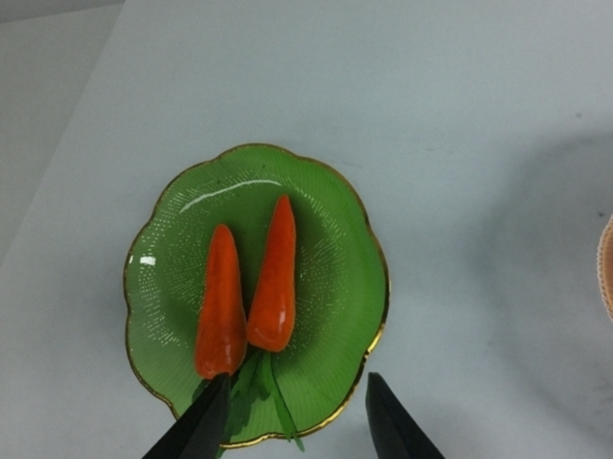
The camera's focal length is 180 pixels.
required gripper move to reach the orange carrot located at (268, 306) (cm; count right and up and forward as positive): -2.7, 0.9, 5.3
offset from gripper axis to point (401, 158) (cm; use signs: + is right and up): 10.1, 13.4
forward gripper travel left to point (536, 212) (cm): 7.3
